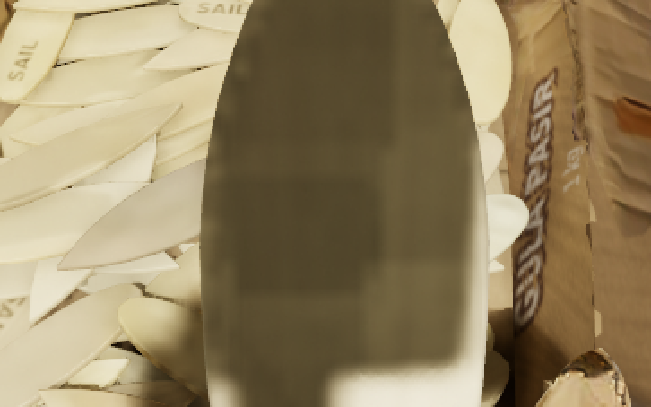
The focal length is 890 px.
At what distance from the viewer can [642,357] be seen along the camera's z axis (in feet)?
1.011

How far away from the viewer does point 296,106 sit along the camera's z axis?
0.088m

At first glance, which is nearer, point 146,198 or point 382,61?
point 382,61

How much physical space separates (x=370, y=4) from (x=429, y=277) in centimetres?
3.0

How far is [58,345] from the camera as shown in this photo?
347 millimetres

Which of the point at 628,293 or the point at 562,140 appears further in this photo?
the point at 562,140

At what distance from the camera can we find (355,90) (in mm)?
87

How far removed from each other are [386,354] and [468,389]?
0.037 ft

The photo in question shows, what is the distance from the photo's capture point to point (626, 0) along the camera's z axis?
43.8 cm

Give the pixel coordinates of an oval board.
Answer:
(26, 40)

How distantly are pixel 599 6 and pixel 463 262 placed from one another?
0.366 metres

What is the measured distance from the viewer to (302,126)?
0.089 metres

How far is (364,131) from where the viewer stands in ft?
0.291

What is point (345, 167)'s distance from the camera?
0.090 m

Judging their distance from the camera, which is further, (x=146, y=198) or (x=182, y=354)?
(x=146, y=198)

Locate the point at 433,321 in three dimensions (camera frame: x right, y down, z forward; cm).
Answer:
(1.2, 1.3, 9.9)

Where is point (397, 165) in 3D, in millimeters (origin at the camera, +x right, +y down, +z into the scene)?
(7, -4, 90)

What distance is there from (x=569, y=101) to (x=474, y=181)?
317 mm
